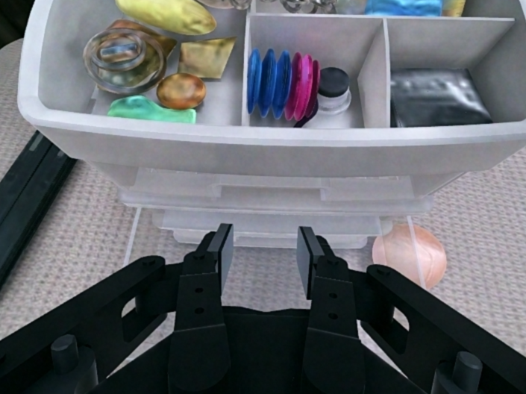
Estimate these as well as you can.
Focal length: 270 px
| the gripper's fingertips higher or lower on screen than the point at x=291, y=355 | higher |
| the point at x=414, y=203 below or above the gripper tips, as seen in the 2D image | above |
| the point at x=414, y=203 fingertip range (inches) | 4 |
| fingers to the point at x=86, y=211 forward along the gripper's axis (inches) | 6 |
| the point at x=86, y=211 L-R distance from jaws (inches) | left 8 |
